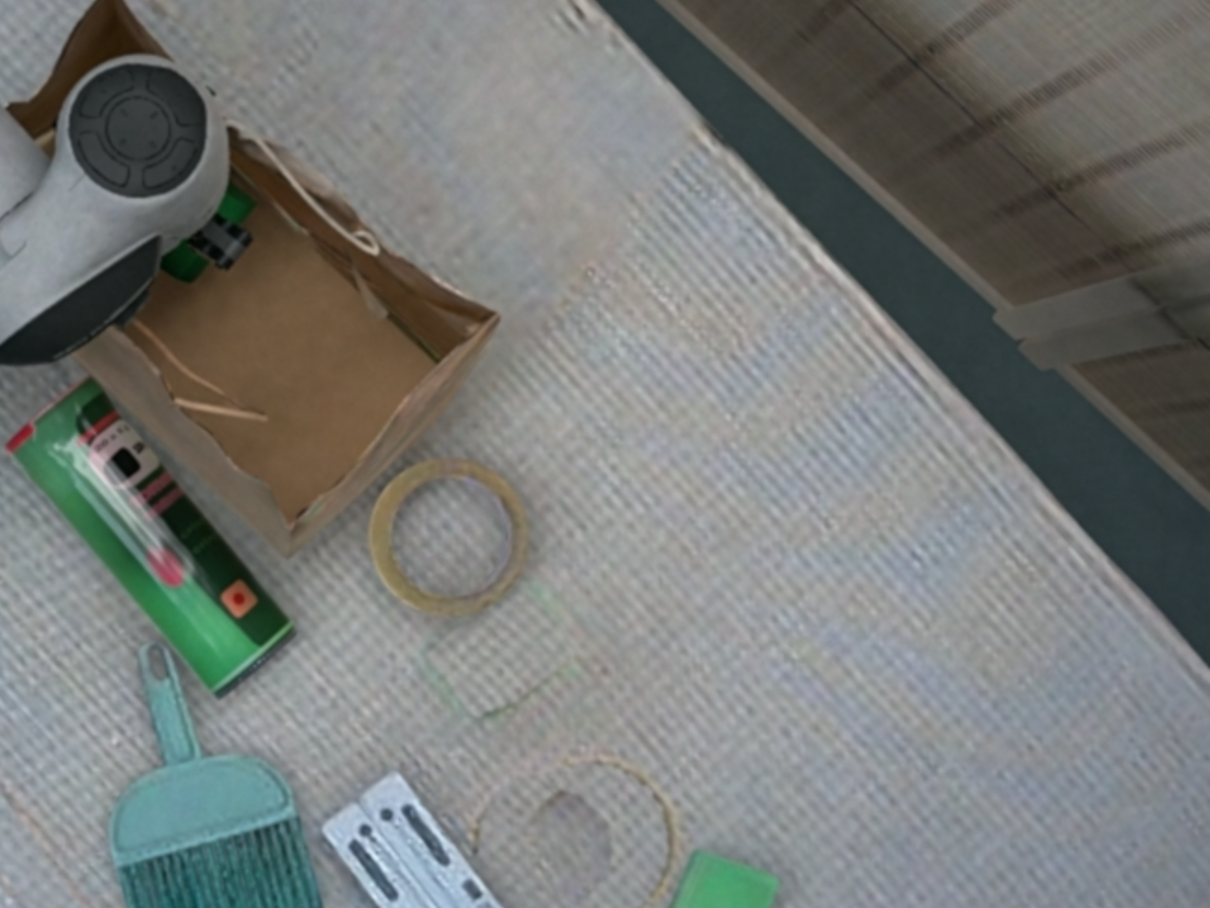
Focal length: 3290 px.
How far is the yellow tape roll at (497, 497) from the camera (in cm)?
209.0
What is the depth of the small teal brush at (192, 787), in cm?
210.6
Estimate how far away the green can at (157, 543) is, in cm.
204.4
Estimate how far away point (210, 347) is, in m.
2.120
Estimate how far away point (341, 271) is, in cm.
212.9
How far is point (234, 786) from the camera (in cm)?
210.8
